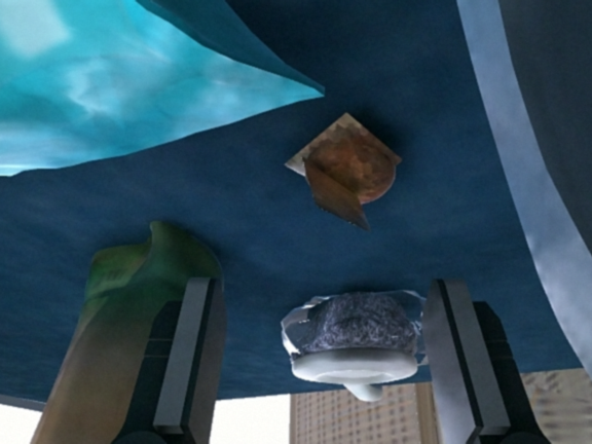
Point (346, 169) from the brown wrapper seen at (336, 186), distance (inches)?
0.3 inches
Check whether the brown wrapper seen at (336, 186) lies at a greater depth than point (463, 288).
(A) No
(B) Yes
(B)
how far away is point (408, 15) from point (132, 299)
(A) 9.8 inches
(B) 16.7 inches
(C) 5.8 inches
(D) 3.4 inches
(C)
